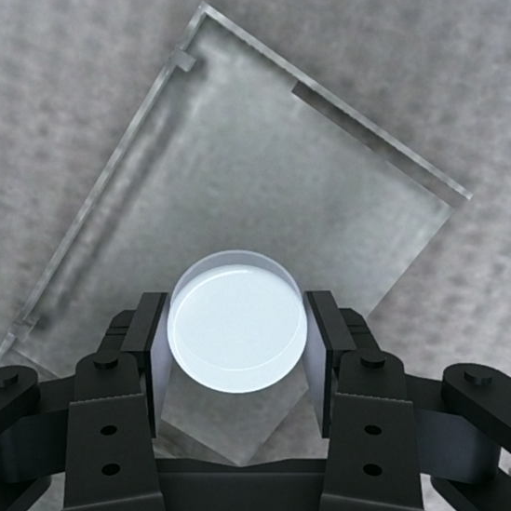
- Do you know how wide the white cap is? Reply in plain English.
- In reality, the white cap is 0.036 m wide.
